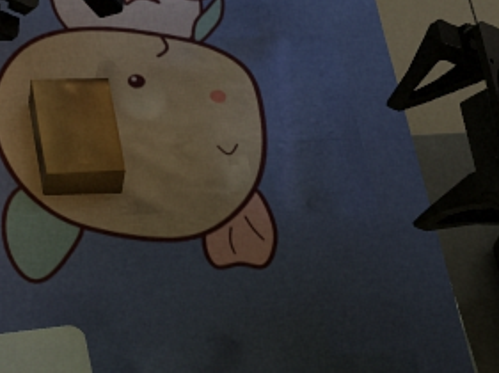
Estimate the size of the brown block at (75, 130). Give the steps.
Physical size ≈ 9.3 cm
Edge pixels: (67, 78), (86, 193)
Size in pixels = √((86 - 67)² + (193 - 78)²) = 117 px
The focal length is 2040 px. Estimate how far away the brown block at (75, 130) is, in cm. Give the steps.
Depth = focal length × physical size / size in pixels = 2040 × 9.3 / 117 = 162.2 cm
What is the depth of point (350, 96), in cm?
165.6
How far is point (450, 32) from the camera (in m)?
1.341
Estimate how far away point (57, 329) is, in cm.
138.7
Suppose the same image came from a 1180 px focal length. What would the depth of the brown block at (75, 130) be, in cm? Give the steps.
Depth = focal length × physical size / size in pixels = 1180 × 9.3 / 117 = 93.8 cm
